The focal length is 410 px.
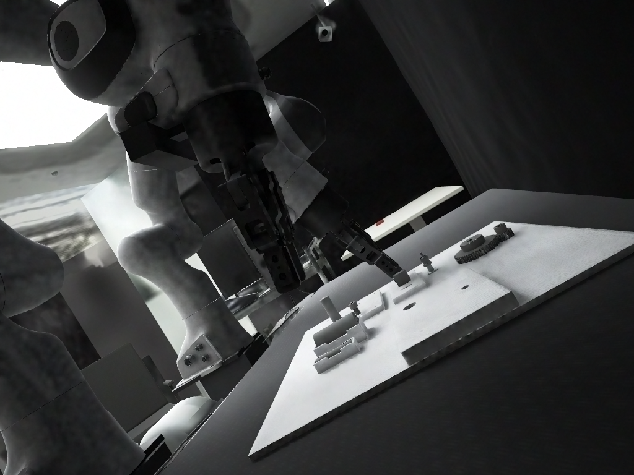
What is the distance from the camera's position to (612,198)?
1.573 feet

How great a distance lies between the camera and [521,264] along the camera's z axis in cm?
42.6

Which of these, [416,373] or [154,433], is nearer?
[416,373]

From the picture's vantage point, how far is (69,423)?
0.540 meters

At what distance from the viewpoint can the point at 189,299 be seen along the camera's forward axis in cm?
101.1

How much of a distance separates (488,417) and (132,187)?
3.169 ft

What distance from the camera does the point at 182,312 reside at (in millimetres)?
1024

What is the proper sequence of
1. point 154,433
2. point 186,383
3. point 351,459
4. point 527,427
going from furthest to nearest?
point 186,383 > point 154,433 > point 351,459 > point 527,427

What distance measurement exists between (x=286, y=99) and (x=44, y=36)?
331 mm

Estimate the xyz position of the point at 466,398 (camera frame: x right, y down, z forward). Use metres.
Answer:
(0.098, 0.106, 0.269)

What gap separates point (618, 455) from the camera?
0.169 m

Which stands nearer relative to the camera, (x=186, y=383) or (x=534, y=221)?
(x=534, y=221)

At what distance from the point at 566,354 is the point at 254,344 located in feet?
2.900

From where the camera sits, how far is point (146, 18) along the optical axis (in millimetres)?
338

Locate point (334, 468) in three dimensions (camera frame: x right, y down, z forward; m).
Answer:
(0.012, 0.159, 0.282)

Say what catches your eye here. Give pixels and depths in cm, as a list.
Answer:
- white task board [537,252]: 43.0 cm
- large gray gear [480,244]: 55.4 cm
- gray thick cylinder [334,331]: 50.5 cm

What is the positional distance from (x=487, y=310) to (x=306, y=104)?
1.518 feet

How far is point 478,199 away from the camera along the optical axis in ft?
3.665
